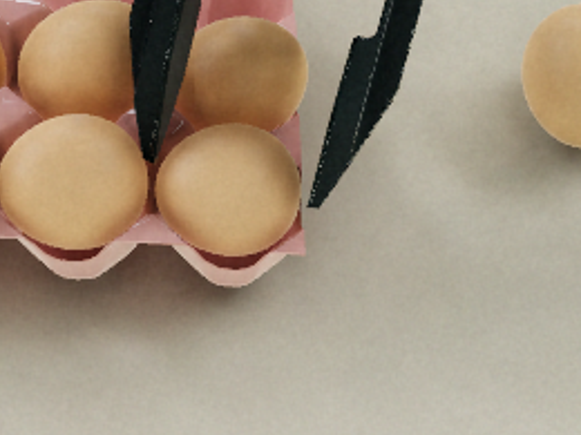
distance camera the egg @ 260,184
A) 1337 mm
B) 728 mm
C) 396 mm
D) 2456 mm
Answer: C)
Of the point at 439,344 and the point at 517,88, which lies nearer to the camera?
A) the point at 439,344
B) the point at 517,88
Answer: A)
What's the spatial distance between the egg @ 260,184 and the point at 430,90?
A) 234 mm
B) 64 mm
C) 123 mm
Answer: C)
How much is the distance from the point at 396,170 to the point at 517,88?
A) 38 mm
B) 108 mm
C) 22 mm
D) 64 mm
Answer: D)
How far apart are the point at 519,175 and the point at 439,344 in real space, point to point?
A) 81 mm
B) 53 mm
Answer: A)
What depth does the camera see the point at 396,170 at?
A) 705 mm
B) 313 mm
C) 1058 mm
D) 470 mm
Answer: D)
